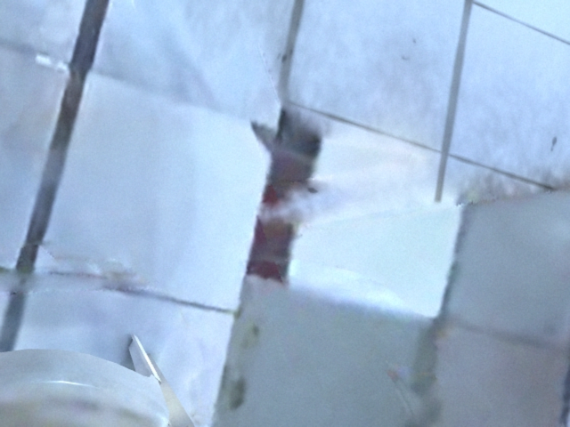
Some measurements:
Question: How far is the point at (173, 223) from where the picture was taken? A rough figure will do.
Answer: 103 cm

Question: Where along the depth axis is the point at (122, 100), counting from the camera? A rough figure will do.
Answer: 101 cm

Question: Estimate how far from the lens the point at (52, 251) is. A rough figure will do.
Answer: 96 cm

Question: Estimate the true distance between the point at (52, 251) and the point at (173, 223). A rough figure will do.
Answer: 18 cm

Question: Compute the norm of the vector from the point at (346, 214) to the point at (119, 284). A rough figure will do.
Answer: 39 cm

